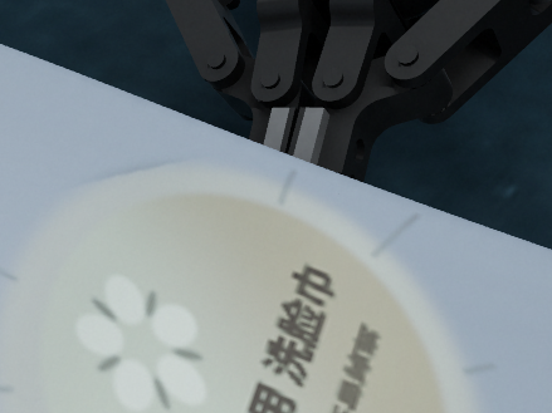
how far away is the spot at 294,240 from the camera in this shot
18.5 centimeters
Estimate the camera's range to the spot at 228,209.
18.5 centimeters
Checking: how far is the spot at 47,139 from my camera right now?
18.4 centimeters
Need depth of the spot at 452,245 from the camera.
19.3 centimeters
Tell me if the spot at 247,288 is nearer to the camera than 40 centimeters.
yes
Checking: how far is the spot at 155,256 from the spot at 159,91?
21.1 centimeters
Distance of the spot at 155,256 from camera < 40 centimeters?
yes
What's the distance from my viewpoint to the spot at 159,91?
37.9 centimeters
